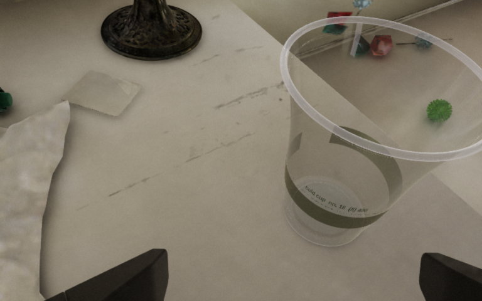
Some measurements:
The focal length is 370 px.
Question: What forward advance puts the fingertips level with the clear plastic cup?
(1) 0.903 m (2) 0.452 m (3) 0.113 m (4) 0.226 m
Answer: 3

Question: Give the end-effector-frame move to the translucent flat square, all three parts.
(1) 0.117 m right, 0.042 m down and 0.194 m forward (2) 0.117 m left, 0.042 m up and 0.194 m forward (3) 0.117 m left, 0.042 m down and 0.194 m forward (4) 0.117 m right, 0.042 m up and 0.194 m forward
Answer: 2

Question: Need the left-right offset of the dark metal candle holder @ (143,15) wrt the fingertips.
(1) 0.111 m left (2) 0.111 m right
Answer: 1

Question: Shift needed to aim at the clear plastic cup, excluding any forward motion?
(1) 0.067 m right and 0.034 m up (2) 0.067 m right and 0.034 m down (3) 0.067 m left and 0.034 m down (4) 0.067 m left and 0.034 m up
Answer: 1

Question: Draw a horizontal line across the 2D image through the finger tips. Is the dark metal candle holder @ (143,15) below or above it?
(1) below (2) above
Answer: 2

